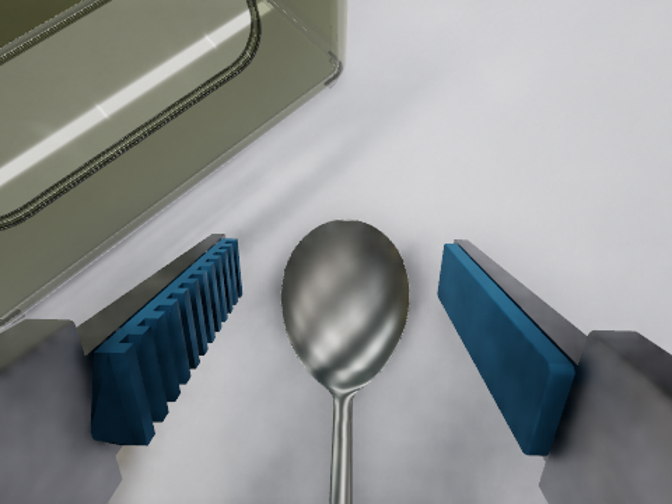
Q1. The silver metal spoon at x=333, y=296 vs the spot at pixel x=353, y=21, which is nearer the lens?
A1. silver metal spoon at x=333, y=296

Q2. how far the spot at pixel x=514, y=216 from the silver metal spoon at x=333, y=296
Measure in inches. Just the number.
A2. 2.7

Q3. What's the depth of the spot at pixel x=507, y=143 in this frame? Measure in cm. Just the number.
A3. 11.9

